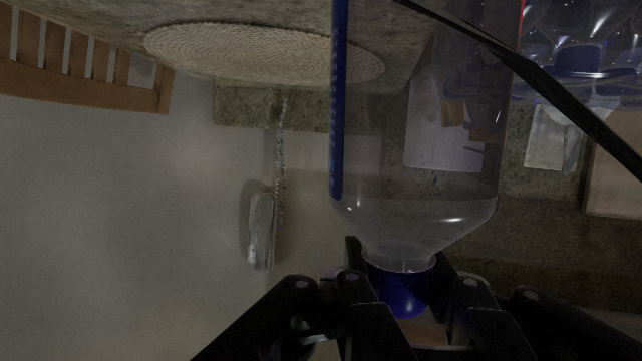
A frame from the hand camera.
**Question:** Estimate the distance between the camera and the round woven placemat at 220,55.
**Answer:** That's 54.2 cm.

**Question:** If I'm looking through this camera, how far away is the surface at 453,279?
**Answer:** 12.8 cm, roughly.

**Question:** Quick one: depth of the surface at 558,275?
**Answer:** It's roughly 80.7 cm from the lens.

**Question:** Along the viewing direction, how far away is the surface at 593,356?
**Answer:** Its depth is about 9.8 cm.

